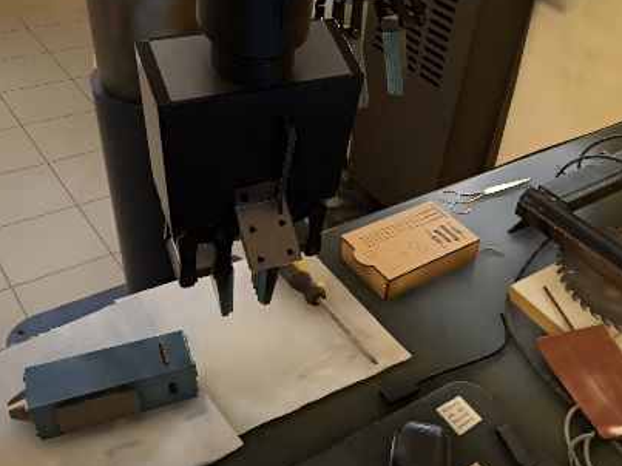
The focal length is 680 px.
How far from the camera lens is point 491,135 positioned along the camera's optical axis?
5.579ft

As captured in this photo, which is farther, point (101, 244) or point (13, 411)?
point (101, 244)

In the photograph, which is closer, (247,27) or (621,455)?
(247,27)

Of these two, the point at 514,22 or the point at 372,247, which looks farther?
the point at 514,22

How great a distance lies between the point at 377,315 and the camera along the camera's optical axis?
2.238ft

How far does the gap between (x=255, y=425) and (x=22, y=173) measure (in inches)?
72.03

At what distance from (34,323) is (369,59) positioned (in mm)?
1020

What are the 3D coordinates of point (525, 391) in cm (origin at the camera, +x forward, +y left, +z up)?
(61.1, -20.0, -14.7)

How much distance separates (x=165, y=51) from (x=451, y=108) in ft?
4.403

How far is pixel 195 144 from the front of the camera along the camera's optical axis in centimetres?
31.0

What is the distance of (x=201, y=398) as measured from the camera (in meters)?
0.586

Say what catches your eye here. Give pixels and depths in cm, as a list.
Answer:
- blue box (136, 383): 54.9 cm
- reddish-brown sandpaper sheet (610, 414): 57.3 cm

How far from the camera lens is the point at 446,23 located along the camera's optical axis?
1.500m

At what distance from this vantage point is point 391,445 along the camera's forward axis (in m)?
0.522

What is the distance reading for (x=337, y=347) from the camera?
0.643m

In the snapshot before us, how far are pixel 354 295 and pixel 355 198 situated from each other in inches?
50.45

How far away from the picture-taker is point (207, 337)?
2.126 ft

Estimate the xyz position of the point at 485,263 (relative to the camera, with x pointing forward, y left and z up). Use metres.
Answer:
(0.754, -0.198, -0.034)
